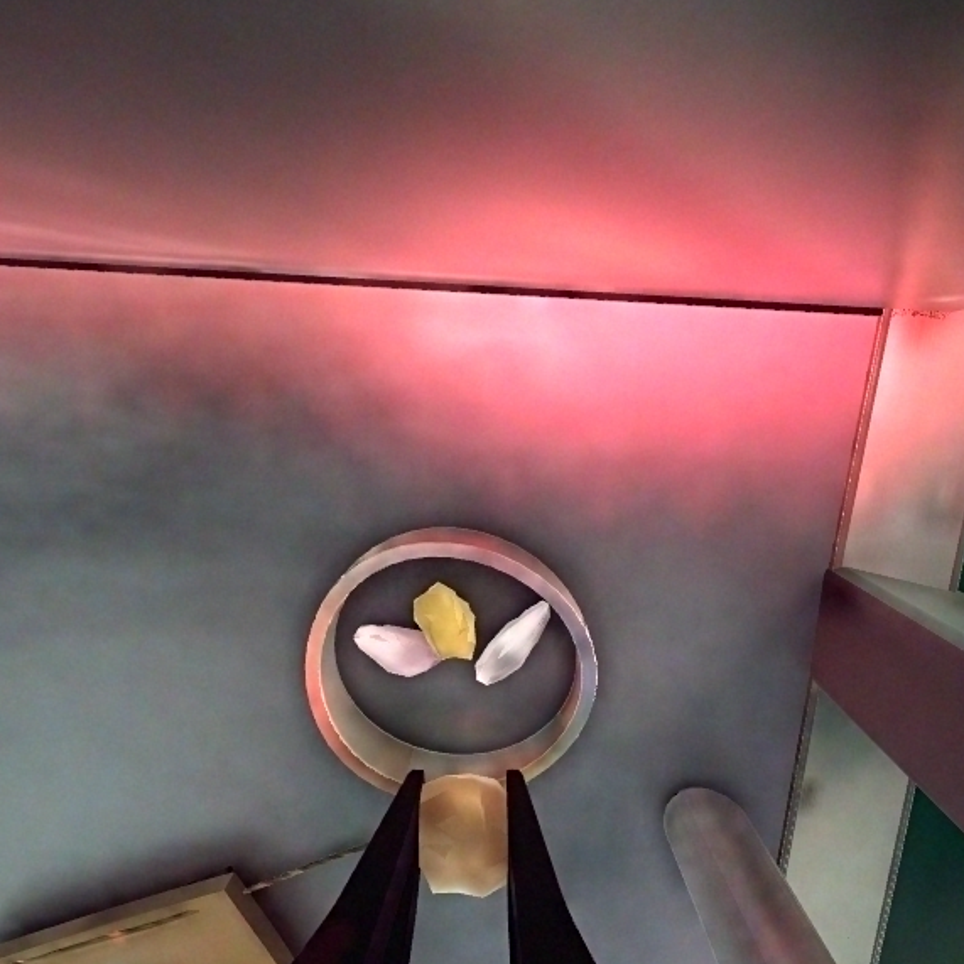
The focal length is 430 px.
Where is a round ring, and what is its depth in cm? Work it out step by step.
Location: (336, 709)
Opposite edges: (305, 665), (593, 652)
Size in pixels = sqrt((593 - 305)^2 + (665 - 652)^2) = 288 px
Actual size ≈ 8.5 cm
Distance from the camera = focal length * actual size / size in pixels = 430 * 8.5 / 288 = 12.7 cm
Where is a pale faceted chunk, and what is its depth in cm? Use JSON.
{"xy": [414, 654], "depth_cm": 13.3}
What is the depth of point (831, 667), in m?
0.128
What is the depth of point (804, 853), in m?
0.147
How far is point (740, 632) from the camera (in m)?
0.135
